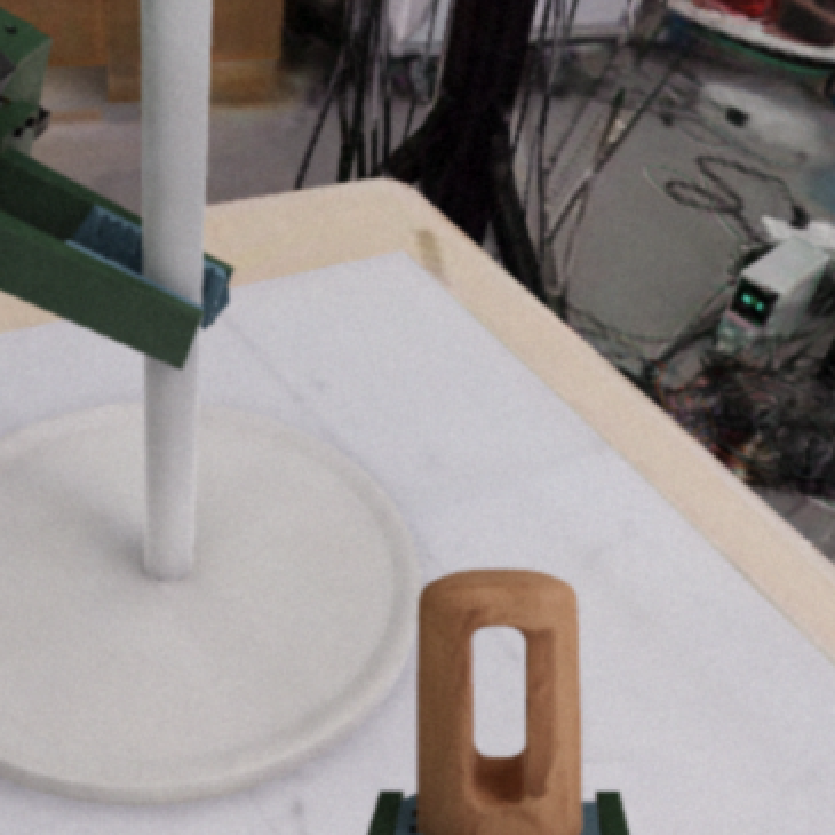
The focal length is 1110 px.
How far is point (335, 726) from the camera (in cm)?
41.4
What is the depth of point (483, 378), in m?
0.609
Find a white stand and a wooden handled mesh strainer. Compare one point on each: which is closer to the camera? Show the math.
White stand: pixel (110, 637), depth ≈ 42.4 cm
Wooden handled mesh strainer: pixel (481, 813), depth ≈ 14.9 cm
Compare the depths: 14.9 < 42.4
Closer: wooden handled mesh strainer
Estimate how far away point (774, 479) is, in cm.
160.7
